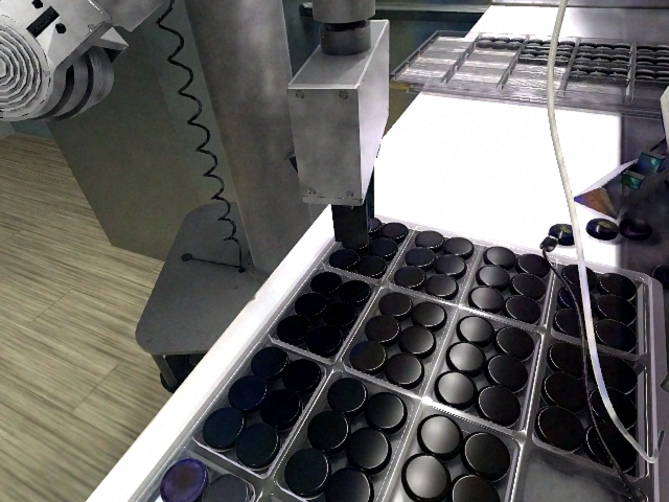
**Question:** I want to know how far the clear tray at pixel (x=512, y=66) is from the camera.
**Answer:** Roughly 0.83 metres.

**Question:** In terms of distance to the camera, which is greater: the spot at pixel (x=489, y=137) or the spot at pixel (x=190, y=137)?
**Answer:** The spot at pixel (x=190, y=137).

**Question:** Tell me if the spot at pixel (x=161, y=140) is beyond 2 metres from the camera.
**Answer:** Nope.

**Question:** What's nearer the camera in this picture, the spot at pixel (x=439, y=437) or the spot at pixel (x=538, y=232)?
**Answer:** The spot at pixel (x=439, y=437).

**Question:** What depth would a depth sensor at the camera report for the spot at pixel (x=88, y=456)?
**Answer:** Roughly 1.18 metres.

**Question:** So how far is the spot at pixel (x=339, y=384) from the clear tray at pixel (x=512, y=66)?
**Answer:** Roughly 0.75 metres.

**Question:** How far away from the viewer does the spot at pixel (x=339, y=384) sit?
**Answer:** Roughly 0.34 metres.

